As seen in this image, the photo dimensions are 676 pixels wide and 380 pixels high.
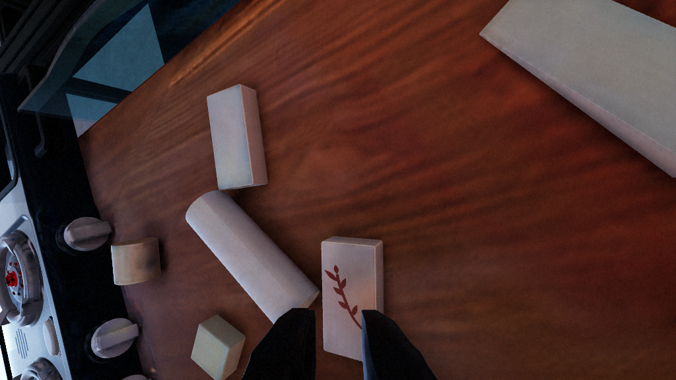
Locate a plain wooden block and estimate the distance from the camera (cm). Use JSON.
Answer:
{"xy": [220, 336], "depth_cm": 18.6}

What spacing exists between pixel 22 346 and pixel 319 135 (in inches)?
13.73

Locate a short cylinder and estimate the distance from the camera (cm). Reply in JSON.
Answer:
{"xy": [136, 258], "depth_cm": 20.7}

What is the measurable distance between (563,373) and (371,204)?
0.356 feet

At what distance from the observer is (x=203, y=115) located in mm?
201

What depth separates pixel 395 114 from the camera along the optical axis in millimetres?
142

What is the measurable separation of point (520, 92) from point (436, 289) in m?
0.10

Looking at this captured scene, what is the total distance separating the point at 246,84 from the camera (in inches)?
7.19

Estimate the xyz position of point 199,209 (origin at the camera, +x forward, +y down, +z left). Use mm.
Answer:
(166, 12, 83)

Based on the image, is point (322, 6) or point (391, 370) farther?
point (322, 6)

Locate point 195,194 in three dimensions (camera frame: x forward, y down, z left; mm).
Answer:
(209, 4, 107)

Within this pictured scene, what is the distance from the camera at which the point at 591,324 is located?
112 mm

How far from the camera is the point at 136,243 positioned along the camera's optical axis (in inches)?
8.17

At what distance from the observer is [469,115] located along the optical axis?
128 mm

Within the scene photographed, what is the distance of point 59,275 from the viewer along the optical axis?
22.7cm

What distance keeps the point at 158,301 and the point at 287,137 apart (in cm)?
18.5

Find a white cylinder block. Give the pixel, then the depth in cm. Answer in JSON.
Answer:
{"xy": [246, 262], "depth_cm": 15.3}

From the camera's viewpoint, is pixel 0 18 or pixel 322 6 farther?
pixel 0 18

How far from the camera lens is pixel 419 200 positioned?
13.9 cm

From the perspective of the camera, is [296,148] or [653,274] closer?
[653,274]

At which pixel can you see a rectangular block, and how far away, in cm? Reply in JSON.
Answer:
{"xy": [229, 115], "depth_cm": 17.1}
